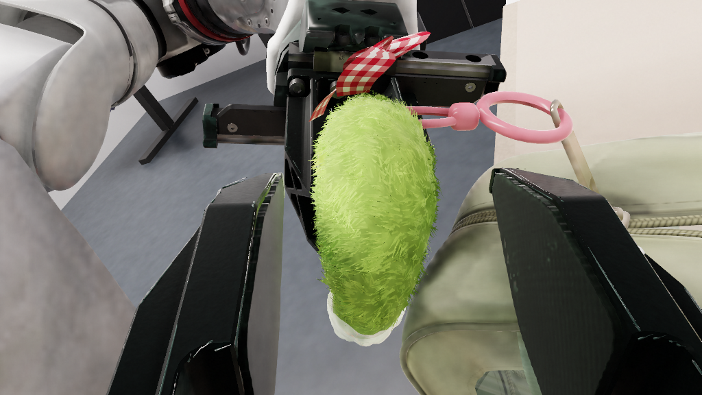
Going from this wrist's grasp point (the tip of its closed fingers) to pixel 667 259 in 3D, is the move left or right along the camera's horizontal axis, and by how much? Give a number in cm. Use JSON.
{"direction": "right", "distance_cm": 6.4}

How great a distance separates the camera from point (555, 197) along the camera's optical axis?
0.079m

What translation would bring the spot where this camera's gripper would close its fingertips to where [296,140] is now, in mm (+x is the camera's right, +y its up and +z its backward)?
(-24, 13, -59)

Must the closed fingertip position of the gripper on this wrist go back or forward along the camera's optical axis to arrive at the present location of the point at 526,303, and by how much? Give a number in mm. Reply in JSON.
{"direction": "back", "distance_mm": 19}

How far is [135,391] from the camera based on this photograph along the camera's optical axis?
0.198 feet

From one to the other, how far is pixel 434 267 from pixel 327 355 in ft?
4.365

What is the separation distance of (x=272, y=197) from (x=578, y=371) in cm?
5.1

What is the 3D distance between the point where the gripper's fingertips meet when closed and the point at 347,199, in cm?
1.7

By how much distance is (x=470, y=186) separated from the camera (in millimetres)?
1659

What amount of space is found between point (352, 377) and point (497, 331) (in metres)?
1.264

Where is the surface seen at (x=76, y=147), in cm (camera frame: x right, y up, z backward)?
(-12.3, 2.3, -24.1)

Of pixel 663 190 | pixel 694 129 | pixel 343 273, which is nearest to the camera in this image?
pixel 343 273

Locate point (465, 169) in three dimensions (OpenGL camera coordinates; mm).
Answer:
(370, 92, -1733)

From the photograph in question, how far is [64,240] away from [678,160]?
0.697ft

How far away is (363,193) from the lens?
9.4 cm

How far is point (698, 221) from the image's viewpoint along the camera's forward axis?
0.134m

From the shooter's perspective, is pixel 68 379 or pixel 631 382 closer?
pixel 631 382

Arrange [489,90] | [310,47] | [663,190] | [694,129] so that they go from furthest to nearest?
[694,129], [489,90], [310,47], [663,190]

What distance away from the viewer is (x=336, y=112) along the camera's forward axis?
0.109 metres

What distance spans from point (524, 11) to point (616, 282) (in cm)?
61.5

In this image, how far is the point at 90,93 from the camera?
9.57 inches

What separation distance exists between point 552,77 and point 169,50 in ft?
1.085

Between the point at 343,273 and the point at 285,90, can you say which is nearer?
the point at 343,273

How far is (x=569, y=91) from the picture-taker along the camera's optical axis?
0.463 meters

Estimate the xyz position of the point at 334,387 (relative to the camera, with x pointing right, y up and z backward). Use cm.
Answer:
(-4.2, -47.1, -133.6)

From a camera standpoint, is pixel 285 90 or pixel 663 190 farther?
pixel 285 90

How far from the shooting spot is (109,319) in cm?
21.7
